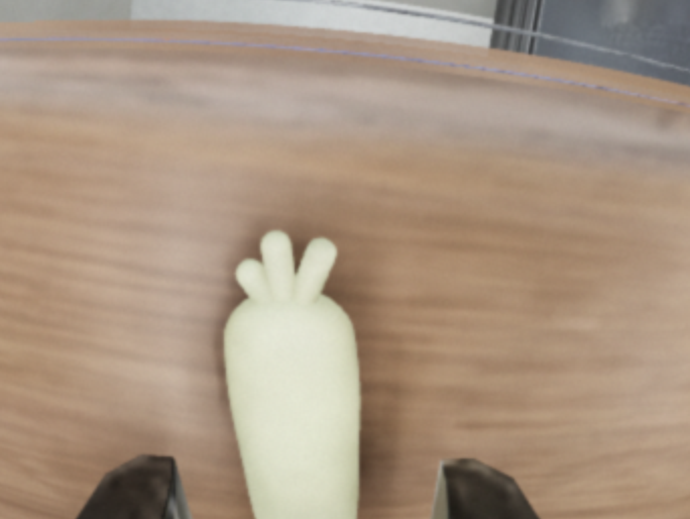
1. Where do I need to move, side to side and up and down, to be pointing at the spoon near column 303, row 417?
1 mm left, 15 mm up
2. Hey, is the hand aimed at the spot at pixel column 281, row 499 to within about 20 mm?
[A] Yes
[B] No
A
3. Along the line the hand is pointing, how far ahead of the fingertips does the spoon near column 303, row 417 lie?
7 mm
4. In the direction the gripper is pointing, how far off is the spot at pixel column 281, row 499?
7 mm
